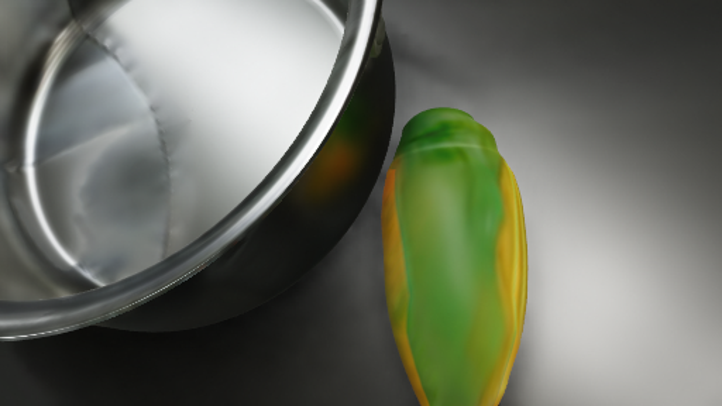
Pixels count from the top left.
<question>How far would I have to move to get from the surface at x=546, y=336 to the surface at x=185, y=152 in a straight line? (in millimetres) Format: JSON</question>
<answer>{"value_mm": 148}</answer>
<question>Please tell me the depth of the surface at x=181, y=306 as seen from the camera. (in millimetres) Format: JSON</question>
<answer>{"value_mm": 175}</answer>
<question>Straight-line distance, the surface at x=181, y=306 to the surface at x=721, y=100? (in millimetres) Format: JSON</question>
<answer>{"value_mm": 185}</answer>
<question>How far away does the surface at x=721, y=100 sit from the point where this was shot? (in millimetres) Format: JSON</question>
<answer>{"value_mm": 205}</answer>
